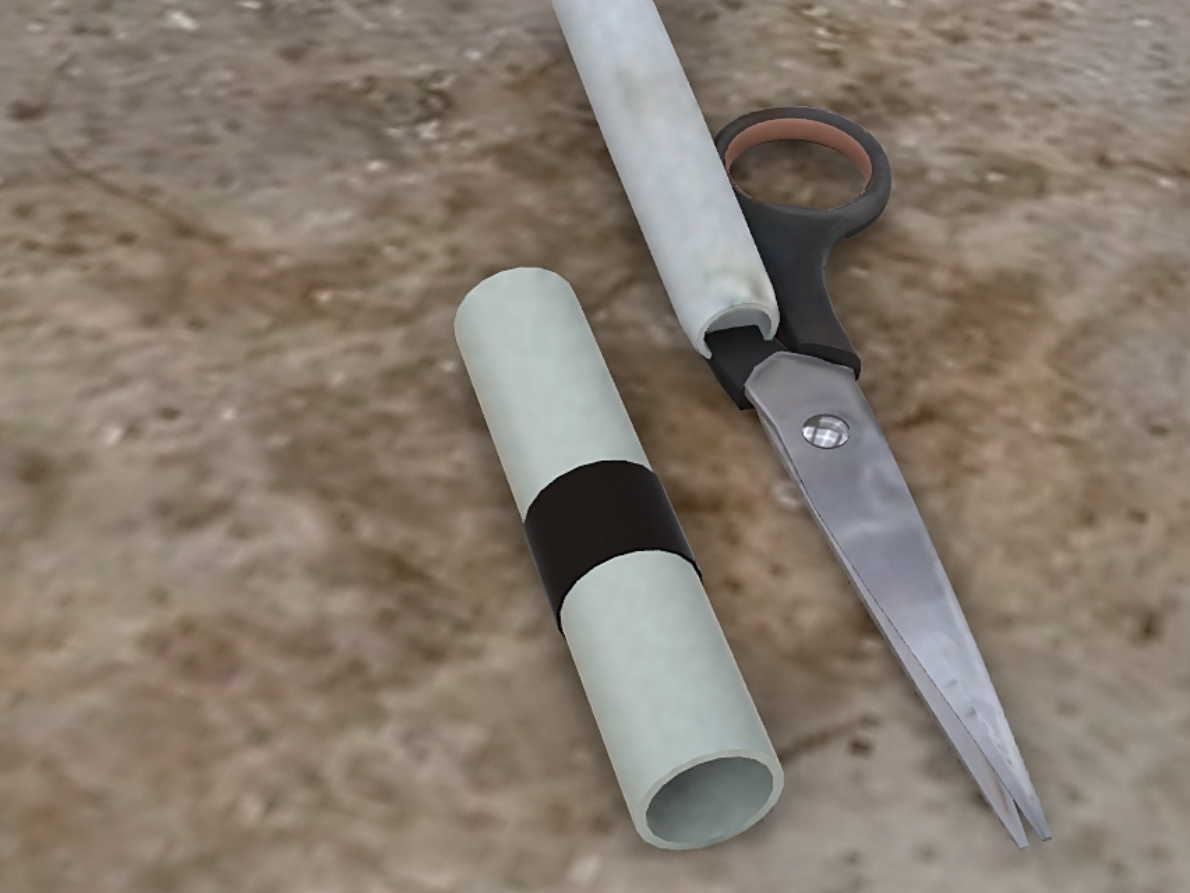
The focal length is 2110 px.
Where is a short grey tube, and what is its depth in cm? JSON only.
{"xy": [652, 688], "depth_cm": 24.0}
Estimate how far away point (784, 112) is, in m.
0.341
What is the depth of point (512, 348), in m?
0.281
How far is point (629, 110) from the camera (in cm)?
32.1
